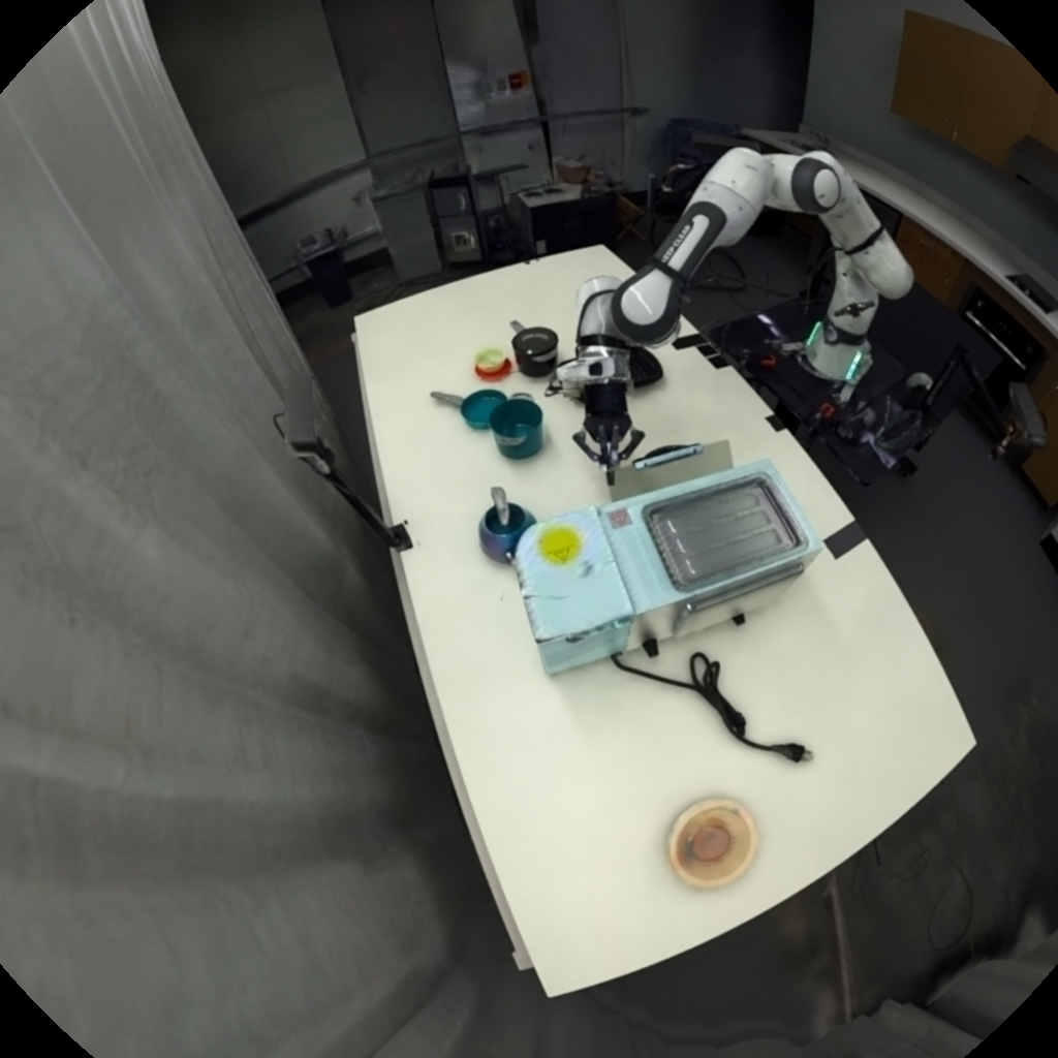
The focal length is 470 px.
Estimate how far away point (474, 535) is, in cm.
92.3
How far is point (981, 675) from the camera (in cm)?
124.5
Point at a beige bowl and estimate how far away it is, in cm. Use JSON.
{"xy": [710, 810], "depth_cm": 60.0}
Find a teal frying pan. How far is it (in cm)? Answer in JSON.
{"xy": [473, 414], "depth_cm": 108.7}
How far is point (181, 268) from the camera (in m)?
0.56
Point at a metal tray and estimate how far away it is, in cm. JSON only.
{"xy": [695, 526], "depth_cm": 66.2}
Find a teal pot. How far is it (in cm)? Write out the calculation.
Location: (510, 426)
Endpoints: (508, 397), (528, 457)
Span in pixels = √((528 - 508)² + (457 - 397)²) = 63 px
Actual span ≈ 13.9 cm
Depth = focal length × actual span / span in pixels = 470 × 13.9 / 63 = 103.7 cm
